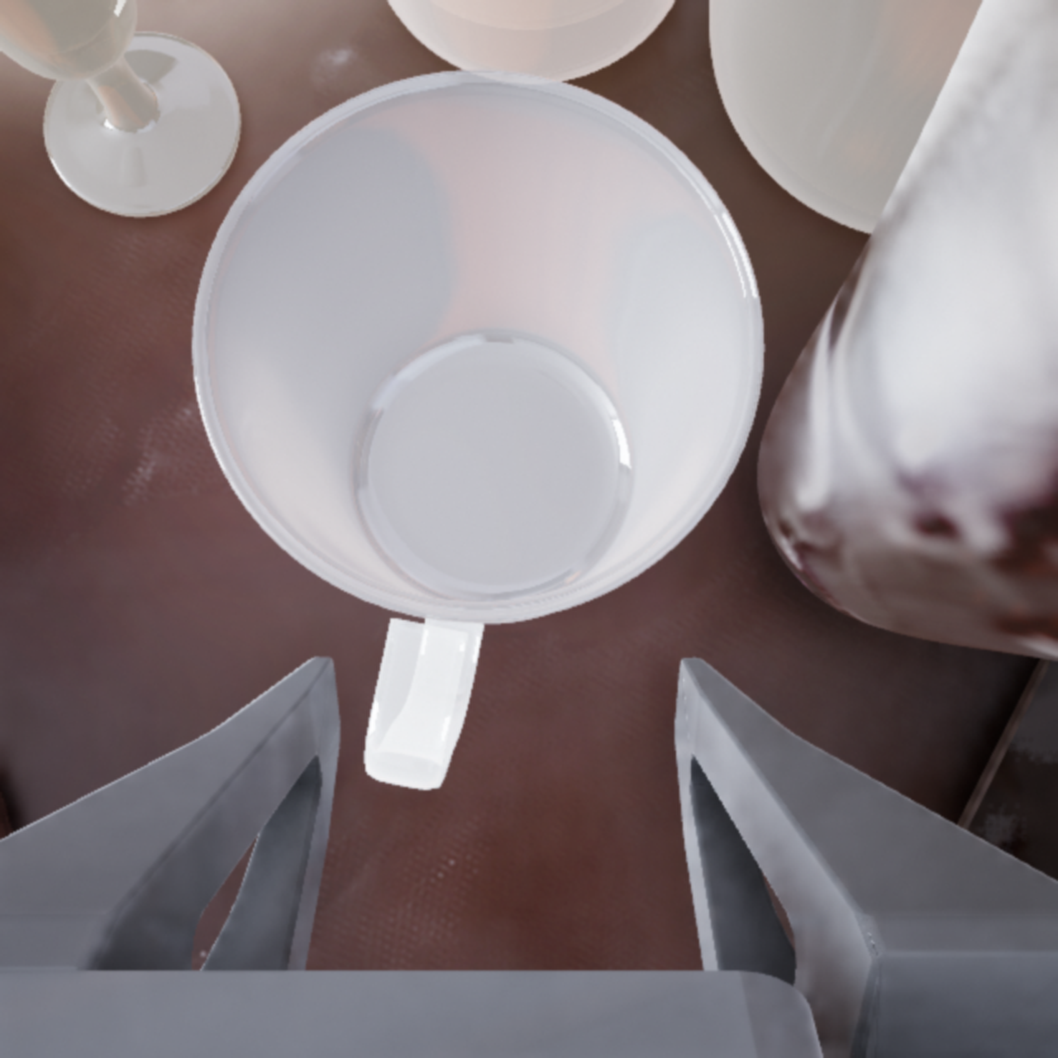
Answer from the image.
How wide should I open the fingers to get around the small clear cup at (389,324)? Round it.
3 inches
